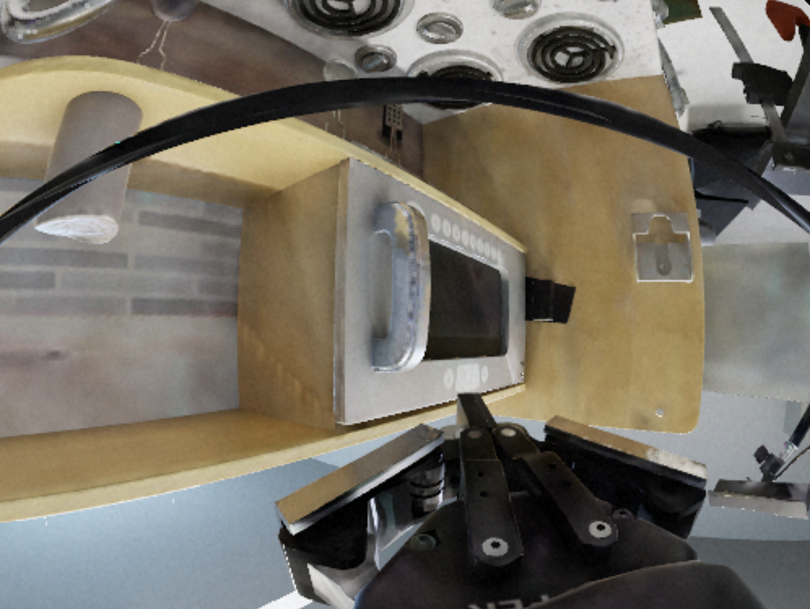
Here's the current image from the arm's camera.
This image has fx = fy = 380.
### lateral delta fingertips to the hanging utensil at (166, 4)
Estimate: 21.8 cm to the left.

### Tell me how much farther the gripper must advance to line up with the microwave door at (435, 271).
Around 15.5 cm to go.

### How much should the end effector move right or left, up or down, and forward or back to get to the point at (176, 329)?
Travel 20.0 cm to the left, 1.8 cm up and 9.4 cm forward.

### wrist view, how much up or down to line the jaws with the hanging utensil at (166, 4)?
Just 29.7 cm up.

### How big is the sideways gap from the hand to the point at (204, 21), and which way?
22.9 cm to the left, approximately.

### Horizontal alignment with the point at (581, 209) requires moving which way, left or right?
The point at (581, 209)? right.

### Please report the up or down distance, in the wrist camera image, between the gripper's pointing line and the microwave door at (435, 271).
Estimate: 5.0 cm up.

### What's the vertical misalignment between the gripper heading and the point at (204, 21), seen in the wrist cam?
Go 33.0 cm up.

